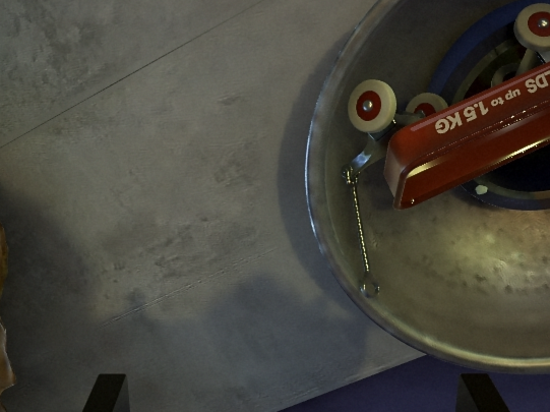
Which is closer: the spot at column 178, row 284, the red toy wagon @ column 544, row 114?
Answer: The red toy wagon @ column 544, row 114
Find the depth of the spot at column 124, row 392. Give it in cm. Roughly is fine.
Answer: 17cm
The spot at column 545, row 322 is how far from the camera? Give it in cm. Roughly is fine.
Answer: 33cm
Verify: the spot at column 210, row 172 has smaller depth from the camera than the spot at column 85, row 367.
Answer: Yes
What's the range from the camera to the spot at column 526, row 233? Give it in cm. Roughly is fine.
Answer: 36cm
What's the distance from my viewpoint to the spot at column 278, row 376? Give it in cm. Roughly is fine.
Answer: 42cm
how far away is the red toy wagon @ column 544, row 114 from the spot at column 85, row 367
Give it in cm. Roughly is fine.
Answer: 30cm
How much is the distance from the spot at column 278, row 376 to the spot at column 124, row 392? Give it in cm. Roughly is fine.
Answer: 26cm
